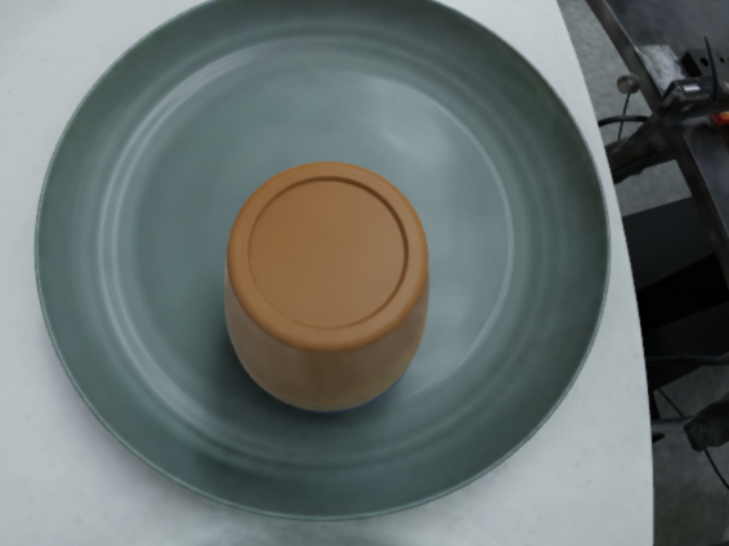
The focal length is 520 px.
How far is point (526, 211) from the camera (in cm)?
23.6
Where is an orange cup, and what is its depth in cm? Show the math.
Location: (294, 273)
Edges: (224, 285), (428, 285)
Span in the image = 428 − 224 = 204 px
Actual span ≈ 5.1 cm
Depth = focal length × actual span / span in the image = 520 × 5.1 / 204 = 13.0 cm
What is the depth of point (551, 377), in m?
0.194
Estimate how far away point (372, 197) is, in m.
0.135
